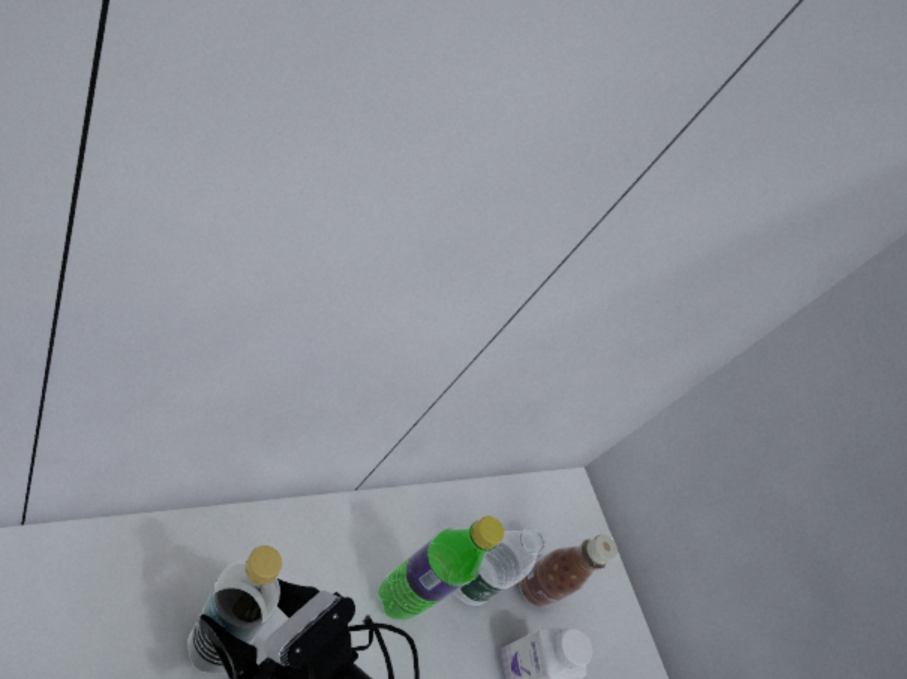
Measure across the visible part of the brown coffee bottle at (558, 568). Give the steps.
True span: about 5.5 cm
Opposite edges: (549, 553), (573, 593)
Span in pixels = sqrt((573 - 549)^2 + (593 - 553)^2) = 47 px
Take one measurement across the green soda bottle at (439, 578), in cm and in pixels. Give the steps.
True span: about 6.0 cm
Opposite edges: (418, 548), (451, 595)
Span in pixels = sqrt((451 - 418)^2 + (595 - 548)^2) = 57 px
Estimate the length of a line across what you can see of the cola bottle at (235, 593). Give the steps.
True span: about 6.0 cm
Opposite edges: (215, 581), (271, 614)
Span in pixels = sqrt((271 - 215)^2 + (614 - 581)^2) = 65 px
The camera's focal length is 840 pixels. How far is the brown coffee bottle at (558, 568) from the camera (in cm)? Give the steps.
Depth = focal length * true span / span in pixels = 840 * 5.5 / 47 = 98.3 cm
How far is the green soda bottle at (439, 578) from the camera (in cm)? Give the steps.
Depth = focal length * true span / span in pixels = 840 * 6.0 / 57 = 88.4 cm
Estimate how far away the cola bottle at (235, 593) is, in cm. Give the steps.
Depth = focal length * true span / span in pixels = 840 * 6.0 / 65 = 77.5 cm
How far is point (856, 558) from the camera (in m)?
0.89
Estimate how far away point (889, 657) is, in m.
0.86
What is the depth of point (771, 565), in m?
0.98
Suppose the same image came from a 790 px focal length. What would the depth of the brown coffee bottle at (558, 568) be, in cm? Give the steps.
Depth = focal length * true span / span in pixels = 790 * 5.5 / 47 = 92.4 cm
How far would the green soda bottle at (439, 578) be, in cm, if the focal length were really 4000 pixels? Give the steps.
Depth = focal length * true span / span in pixels = 4000 * 6.0 / 57 = 421.1 cm
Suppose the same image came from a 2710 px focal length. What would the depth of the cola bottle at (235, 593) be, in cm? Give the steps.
Depth = focal length * true span / span in pixels = 2710 * 6.0 / 65 = 250.2 cm
